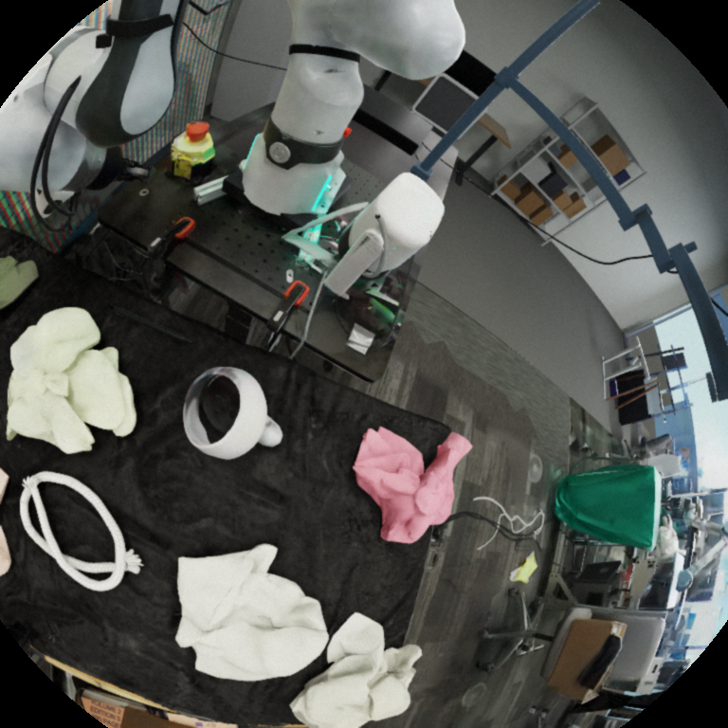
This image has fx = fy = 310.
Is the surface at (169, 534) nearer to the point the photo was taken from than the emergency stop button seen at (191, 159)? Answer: yes
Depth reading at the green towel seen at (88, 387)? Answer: Its depth is about 264 mm.
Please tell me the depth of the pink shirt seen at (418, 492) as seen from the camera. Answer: It's about 366 mm away.
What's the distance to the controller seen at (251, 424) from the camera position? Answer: Depth: 259 mm.
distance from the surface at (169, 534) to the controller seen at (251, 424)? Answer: They're about 214 mm apart.
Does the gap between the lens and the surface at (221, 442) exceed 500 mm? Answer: no
